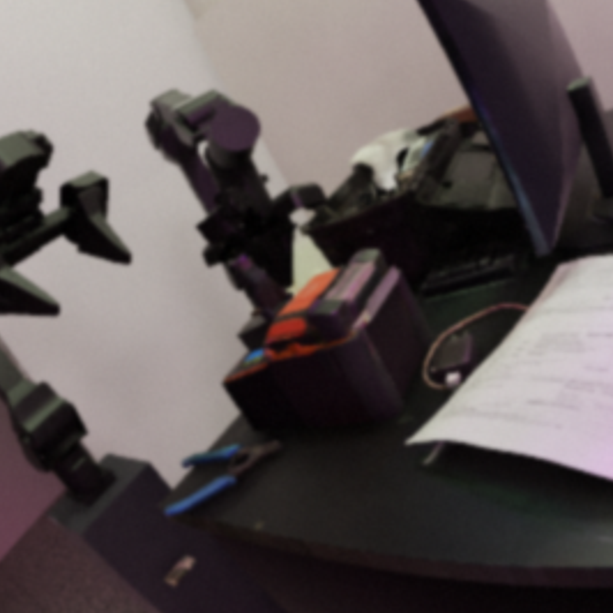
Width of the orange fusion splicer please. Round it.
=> 21 centimeters.
